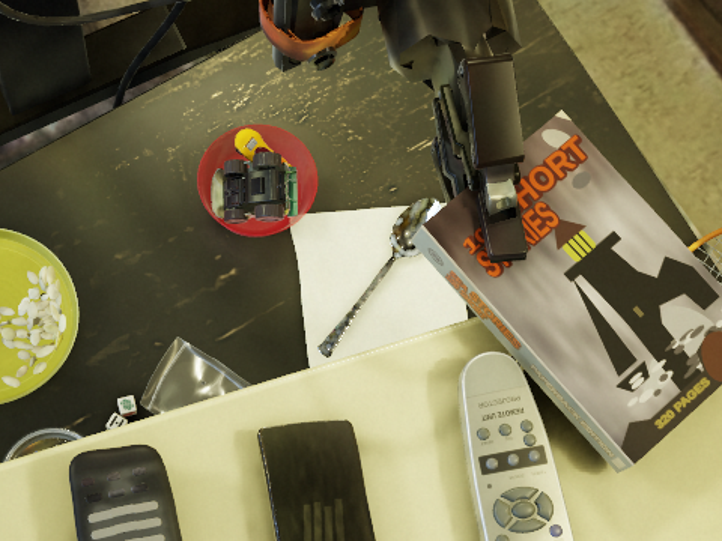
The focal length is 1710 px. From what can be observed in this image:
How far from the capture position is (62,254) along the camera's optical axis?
1712 mm

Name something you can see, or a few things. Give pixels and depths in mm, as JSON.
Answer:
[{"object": "book", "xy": [597, 275], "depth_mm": 924}, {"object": "dark rectangular block", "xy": [325, 456], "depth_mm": 907}, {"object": "silver spoon", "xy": [408, 229], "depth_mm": 1746}, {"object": "silver remote", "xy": [506, 463], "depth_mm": 907}]

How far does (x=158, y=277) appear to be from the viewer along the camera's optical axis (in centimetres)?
171.4

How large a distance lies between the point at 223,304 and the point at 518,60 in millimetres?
415

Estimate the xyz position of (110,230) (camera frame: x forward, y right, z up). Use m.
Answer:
(1.724, -0.253, 0.040)

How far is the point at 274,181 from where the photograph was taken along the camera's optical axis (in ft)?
5.543

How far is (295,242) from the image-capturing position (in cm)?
173.5

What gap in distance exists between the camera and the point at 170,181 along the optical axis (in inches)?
68.70

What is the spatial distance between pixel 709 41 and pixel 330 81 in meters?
0.732

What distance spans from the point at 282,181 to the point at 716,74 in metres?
0.837

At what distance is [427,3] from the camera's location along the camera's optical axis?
0.942 m

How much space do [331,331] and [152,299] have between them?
0.181 m

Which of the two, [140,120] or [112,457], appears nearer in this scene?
[112,457]

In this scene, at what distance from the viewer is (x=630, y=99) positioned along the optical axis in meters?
2.272

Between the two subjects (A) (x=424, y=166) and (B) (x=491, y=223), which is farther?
(A) (x=424, y=166)

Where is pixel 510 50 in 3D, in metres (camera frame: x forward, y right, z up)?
(0.972, 0.085, 0.126)

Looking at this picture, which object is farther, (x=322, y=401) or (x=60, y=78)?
(x=60, y=78)

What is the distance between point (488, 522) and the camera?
0.899 m
